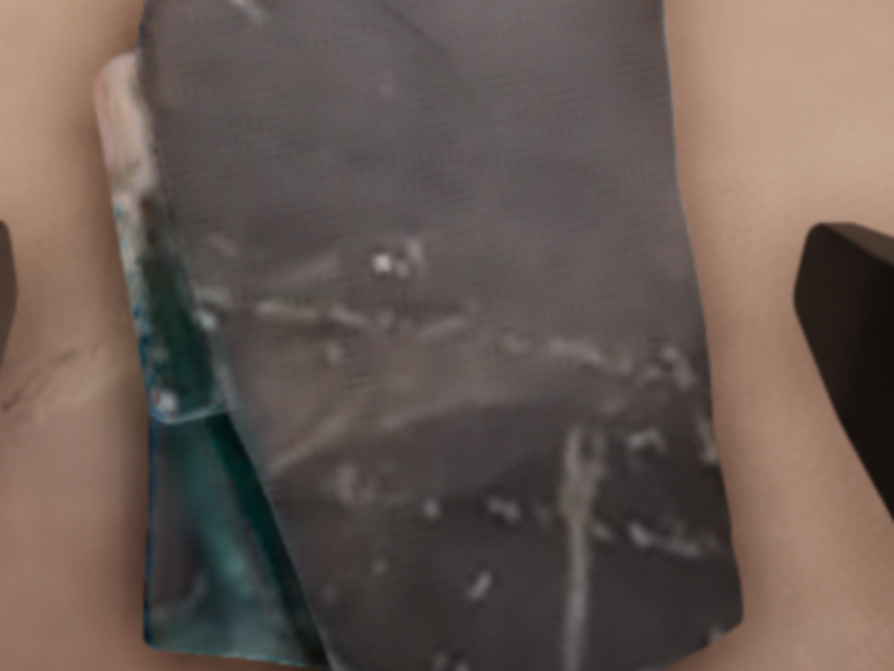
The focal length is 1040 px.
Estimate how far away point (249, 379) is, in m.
0.109
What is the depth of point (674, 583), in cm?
10.7
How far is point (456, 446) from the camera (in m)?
0.110
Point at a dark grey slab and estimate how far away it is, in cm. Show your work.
Location: (333, 344)
Edges: (135, 328), (694, 260)
Apparent size = √((694 − 135)² + (328 − 260)²) = 563 px
Actual size ≈ 6.3 cm
Distance = focal length × actual size ÷ apparent size = 1040 × 6.3 ÷ 563 = 11.6 cm
